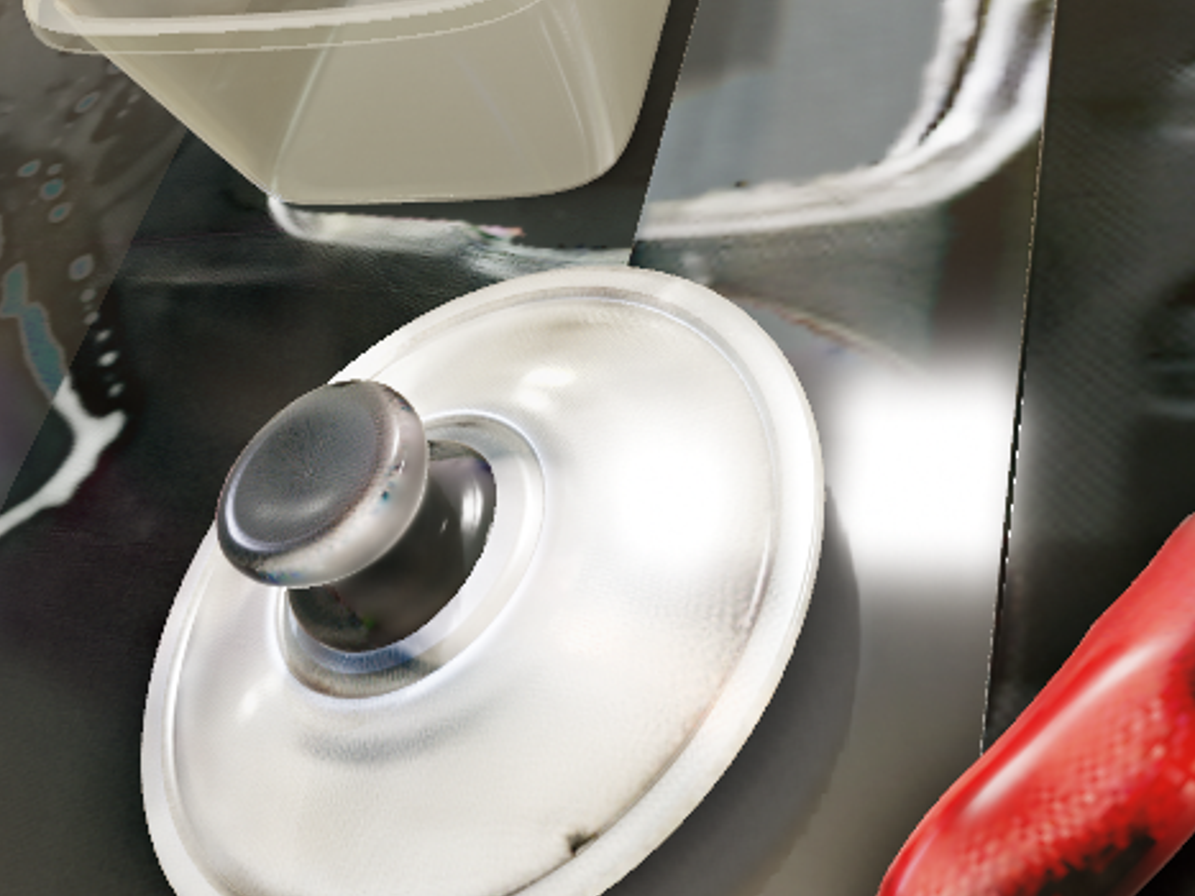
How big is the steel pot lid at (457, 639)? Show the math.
Physical span ≈ 15.2 cm
Edge pixels: (153, 849), (808, 399)
Span in the image = √((808 - 153)² + (849 - 399)²) = 795 px
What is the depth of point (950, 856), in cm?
19.2
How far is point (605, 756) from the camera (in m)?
0.223
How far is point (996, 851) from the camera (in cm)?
19.0
